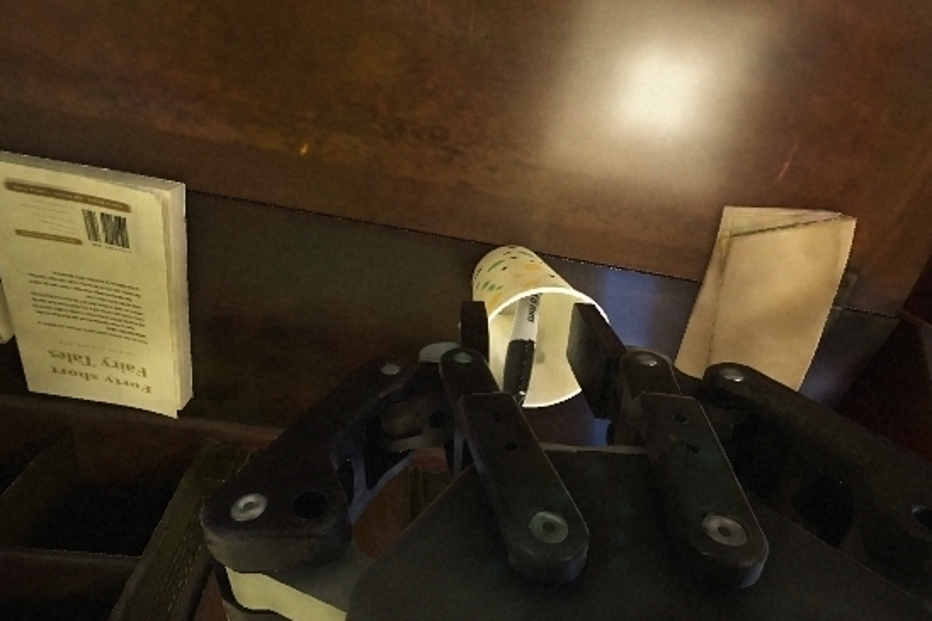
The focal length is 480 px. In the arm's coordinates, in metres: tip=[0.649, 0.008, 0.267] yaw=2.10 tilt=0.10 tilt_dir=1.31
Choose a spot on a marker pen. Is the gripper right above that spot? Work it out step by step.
Marker pen: at (524, 305)
Spot straight below the gripper: (461, 179)
Gap right in the picture: about 0.043 m
Gap up in the picture: about -0.076 m
Picture right, in the arm's axes = (cos(yaw), sin(yaw)) = (cos(2.10), sin(2.10)) = (-0.505, 0.863)
Picture up, in the arm's axes = (-sin(yaw), cos(yaw)) = (-0.863, -0.505)
Move = gap right * picture right + gap up * picture up = 0.043 * (-0.505, 0.863) + (-0.076) * (-0.863, -0.505) = (0.044, 0.075) m
Target = tip + move = (0.649, 0.008) + (0.044, 0.075) = (0.693, 0.083) m
Distance to move = sqrt(0.044^2 + 0.075^2) = 0.087 m
Lined up (within 0.02 m)? 0.087 >= 0.02, so no
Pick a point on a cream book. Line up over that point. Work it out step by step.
Cream book: at (85, 288)
Spot straight below the gripper: (461, 179)
Gap right in the picture: about -0.286 m
Gap up in the picture: about -0.071 m
Picture right, in the arm's axes = (cos(yaw), sin(yaw)) = (cos(2.10), sin(2.10)) = (-0.505, 0.863)
Picture up, in the arm's axes = (-sin(yaw), cos(yaw)) = (-0.863, -0.505)
Move = gap right * picture right + gap up * picture up = -0.286 * (-0.505, 0.863) + (-0.071) * (-0.863, -0.505) = (0.206, -0.211) m
Target = tip + move = (0.649, 0.008) + (0.206, -0.211) = (0.855, -0.203) m
Distance to move = sqrt(0.206^2 + (-0.211)^2) = 0.295 m
Lined up before moving (within 0.02 m)? 0.295 >= 0.02, so no
